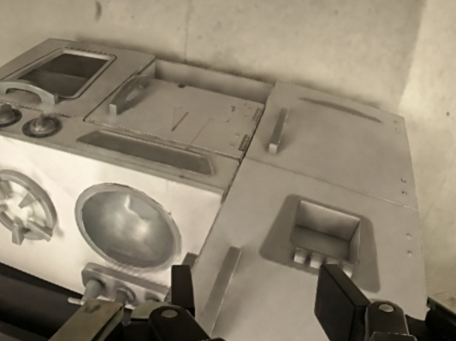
<question>If we only count the gripper's forward direction, how far is the surface at x=269, y=172 from the fingertips, in centimeters? Round it. Don't use digits.</question>
<answer>forty-two centimetres</answer>
<question>How far left or right of the fingertips is the surface at x=282, y=317, in centimeters? Round it. Don't use digits.</question>
<answer>seven centimetres to the right</answer>
<question>Say whether the surface at x=299, y=196 is less than 100 centimetres from the pincer tips. Reply YES or NO.</question>
<answer>YES</answer>
<question>How far above or below the gripper's pointing line does the surface at x=282, y=317 sit in the in-hand camera, in centimeters? Round it. Don't use digits.</question>
<answer>thirteen centimetres down</answer>
<question>What is the projected distance from the fingertips to the surface at x=282, y=317 along the approach direction, in centimeters? Round it. Don't use digits.</question>
<answer>twenty-one centimetres</answer>
